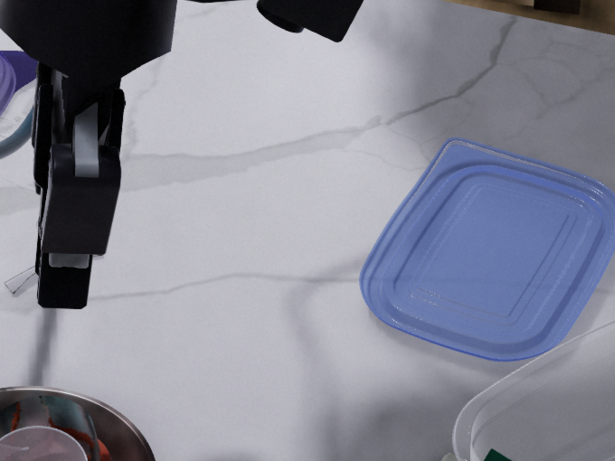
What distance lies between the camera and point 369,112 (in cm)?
112.8

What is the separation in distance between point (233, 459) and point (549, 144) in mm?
306

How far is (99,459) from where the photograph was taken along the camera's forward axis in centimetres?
85.7

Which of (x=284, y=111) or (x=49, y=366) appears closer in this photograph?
(x=49, y=366)

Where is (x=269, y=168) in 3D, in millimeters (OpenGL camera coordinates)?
(-22, 36, -1089)

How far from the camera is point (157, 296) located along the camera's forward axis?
100.8cm

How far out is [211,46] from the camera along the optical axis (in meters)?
1.18

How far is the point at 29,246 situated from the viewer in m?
1.04

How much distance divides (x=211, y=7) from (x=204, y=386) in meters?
0.34

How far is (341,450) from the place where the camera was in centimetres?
92.7

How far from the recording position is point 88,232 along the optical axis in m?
0.77

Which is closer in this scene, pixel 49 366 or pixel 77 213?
pixel 77 213

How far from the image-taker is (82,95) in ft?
2.46

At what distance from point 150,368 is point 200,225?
0.11 meters

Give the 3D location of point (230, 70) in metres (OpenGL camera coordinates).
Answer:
(-0.048, 0.099, -1.158)

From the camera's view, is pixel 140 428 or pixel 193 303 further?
pixel 193 303

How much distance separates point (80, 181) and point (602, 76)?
50.7 cm

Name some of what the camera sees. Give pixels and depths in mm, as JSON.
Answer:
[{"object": "blue lid", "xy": [463, 284], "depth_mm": 1004}, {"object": "dark teal cable", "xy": [2, 151], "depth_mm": 960}]
